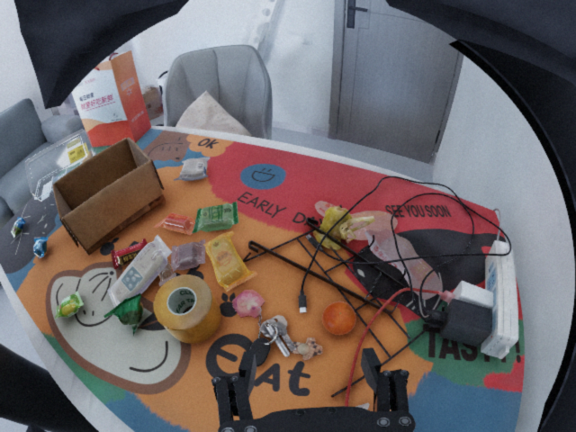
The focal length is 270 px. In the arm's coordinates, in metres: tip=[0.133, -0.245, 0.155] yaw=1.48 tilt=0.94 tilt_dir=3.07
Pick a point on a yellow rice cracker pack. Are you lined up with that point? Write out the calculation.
Yellow rice cracker pack: pixel (225, 274)
Going straight down, the gripper lands at: (303, 389)
Gap right in the picture ~ -0.102 m
Gap up in the picture ~ 0.143 m
Picture right, in the arm's axes = (cos(yaw), sin(yaw)) = (cos(1.48), sin(1.48)) = (0.091, 0.996)
Picture up, in the arm's axes = (-sin(yaw), cos(yaw)) = (-0.996, 0.091)
Move = gap right * picture right + gap up * picture up = -0.102 * (0.091, 0.996) + 0.143 * (-0.996, 0.091) = (-0.152, -0.089) m
Target = tip + move = (0.133, -0.245) + (-0.152, -0.089) = (-0.019, -0.334) m
Distance to move = sqrt((-0.152)**2 + (-0.089)**2) = 0.176 m
Lined up (within 0.02 m)? 0.176 >= 0.02, so no
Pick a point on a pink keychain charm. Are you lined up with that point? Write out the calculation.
Pink keychain charm: pixel (247, 305)
Going straight down, the gripper lands at: (303, 389)
Gap right in the picture ~ -0.071 m
Gap up in the picture ~ 0.109 m
Picture right, in the arm's axes = (cos(yaw), sin(yaw)) = (cos(1.48), sin(1.48)) = (0.091, 0.996)
Picture up, in the arm's axes = (-sin(yaw), cos(yaw)) = (-0.996, 0.091)
Move = gap right * picture right + gap up * picture up = -0.071 * (0.091, 0.996) + 0.109 * (-0.996, 0.091) = (-0.115, -0.061) m
Target = tip + move = (0.133, -0.245) + (-0.115, -0.061) = (0.018, -0.306) m
Distance to move = sqrt((-0.115)**2 + (-0.061)**2) = 0.130 m
Lined up (within 0.02 m)? 0.130 >= 0.02, so no
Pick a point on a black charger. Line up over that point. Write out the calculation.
Black charger: pixel (473, 320)
Going straight down, the gripper lands at: (303, 389)
Gap right in the picture ~ 0.206 m
Gap up in the picture ~ 0.047 m
Picture right, in the arm's axes = (cos(yaw), sin(yaw)) = (cos(1.48), sin(1.48)) = (0.091, 0.996)
Picture up, in the arm's axes = (-sin(yaw), cos(yaw)) = (-0.996, 0.091)
Move = gap right * picture right + gap up * picture up = 0.206 * (0.091, 0.996) + 0.047 * (-0.996, 0.091) = (-0.028, 0.209) m
Target = tip + move = (0.133, -0.245) + (-0.028, 0.209) = (0.105, -0.036) m
Distance to move = sqrt((-0.028)**2 + 0.209**2) = 0.211 m
Lined up before the move (within 0.02 m)? 0.211 >= 0.02, so no
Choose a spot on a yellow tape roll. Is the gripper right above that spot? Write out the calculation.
Yellow tape roll: pixel (199, 296)
Going straight down, the gripper lands at: (303, 389)
Gap right in the picture ~ -0.122 m
Gap up in the picture ~ 0.096 m
Picture right, in the arm's axes = (cos(yaw), sin(yaw)) = (cos(1.48), sin(1.48)) = (0.091, 0.996)
Picture up, in the arm's axes = (-sin(yaw), cos(yaw)) = (-0.996, 0.091)
Move = gap right * picture right + gap up * picture up = -0.122 * (0.091, 0.996) + 0.096 * (-0.996, 0.091) = (-0.107, -0.113) m
Target = tip + move = (0.133, -0.245) + (-0.107, -0.113) = (0.026, -0.358) m
Distance to move = sqrt((-0.107)**2 + (-0.113)**2) = 0.156 m
Lined up (within 0.02 m)? 0.156 >= 0.02, so no
